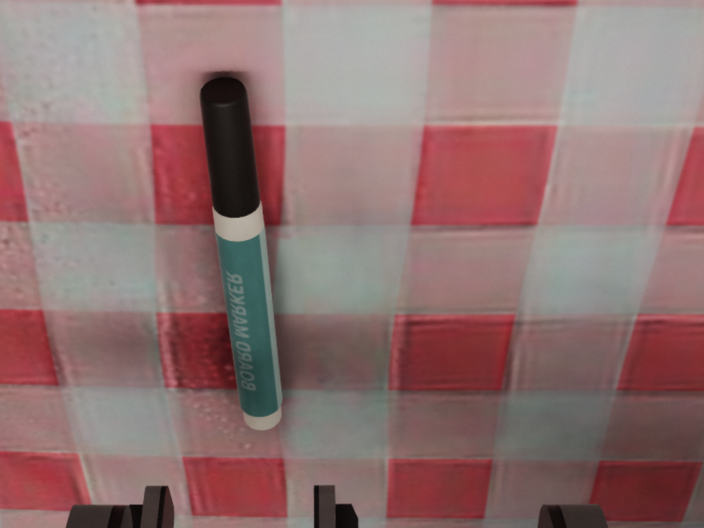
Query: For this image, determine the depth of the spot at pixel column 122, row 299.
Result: 42.0 cm
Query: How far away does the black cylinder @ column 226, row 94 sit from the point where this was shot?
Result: 34.9 cm
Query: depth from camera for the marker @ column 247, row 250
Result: 38.5 cm
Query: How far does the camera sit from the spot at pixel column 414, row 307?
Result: 42.5 cm
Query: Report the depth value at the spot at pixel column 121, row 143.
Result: 37.3 cm
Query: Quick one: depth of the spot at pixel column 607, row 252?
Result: 40.8 cm
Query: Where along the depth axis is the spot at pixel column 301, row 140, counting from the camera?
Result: 37.4 cm
